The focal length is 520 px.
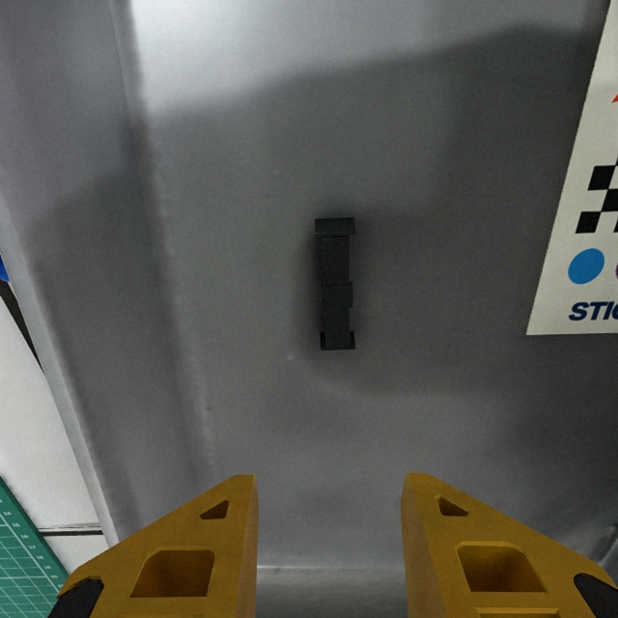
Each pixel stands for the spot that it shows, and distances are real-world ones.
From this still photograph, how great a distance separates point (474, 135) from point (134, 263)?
101mm

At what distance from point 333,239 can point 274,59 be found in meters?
0.05

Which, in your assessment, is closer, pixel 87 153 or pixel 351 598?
pixel 87 153

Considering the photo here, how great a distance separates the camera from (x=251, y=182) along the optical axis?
5.75 inches

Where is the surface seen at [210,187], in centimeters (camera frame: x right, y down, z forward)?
(-2.8, -3.4, 14.7)

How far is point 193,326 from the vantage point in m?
0.18

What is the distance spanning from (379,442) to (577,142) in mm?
132

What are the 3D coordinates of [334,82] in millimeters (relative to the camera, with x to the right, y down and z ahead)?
(6, -57, 130)

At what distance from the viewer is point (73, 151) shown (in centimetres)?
12.2

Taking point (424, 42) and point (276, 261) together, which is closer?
point (424, 42)

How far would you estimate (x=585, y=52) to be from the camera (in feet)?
0.41

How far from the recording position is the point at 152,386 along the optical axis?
0.580ft

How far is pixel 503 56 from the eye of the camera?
0.13 meters

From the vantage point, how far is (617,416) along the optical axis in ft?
0.67

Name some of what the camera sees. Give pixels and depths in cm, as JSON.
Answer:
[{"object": "small black battery clip", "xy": [342, 295], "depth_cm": 15.6}]

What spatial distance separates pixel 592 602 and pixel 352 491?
0.17 metres

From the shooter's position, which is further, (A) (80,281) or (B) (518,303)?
(B) (518,303)

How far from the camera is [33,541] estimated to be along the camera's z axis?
0.26 metres
